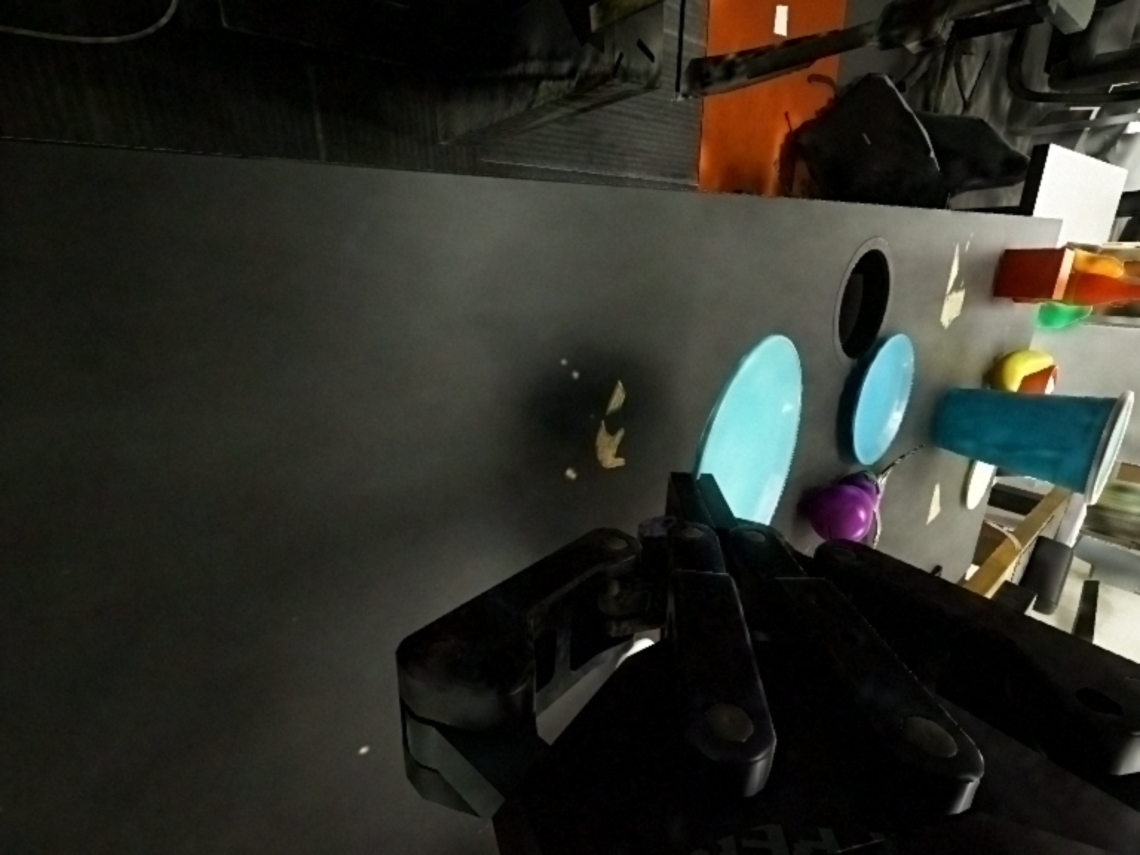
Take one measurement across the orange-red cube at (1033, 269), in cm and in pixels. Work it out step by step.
Real span ≈ 4.7 cm
Edges: (1033, 248), (1033, 298)
Span in the image = 298 − 248 = 50 px
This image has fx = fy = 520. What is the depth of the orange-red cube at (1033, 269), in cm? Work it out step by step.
Depth = focal length × real span / span in the image = 520 × 4.7 / 50 = 48.9 cm
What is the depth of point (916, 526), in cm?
56.4
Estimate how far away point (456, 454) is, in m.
0.182
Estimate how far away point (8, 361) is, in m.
0.108
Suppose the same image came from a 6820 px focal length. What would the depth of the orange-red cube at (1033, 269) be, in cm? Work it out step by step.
Depth = focal length × real span / span in the image = 6820 × 4.7 / 50 = 641.1 cm
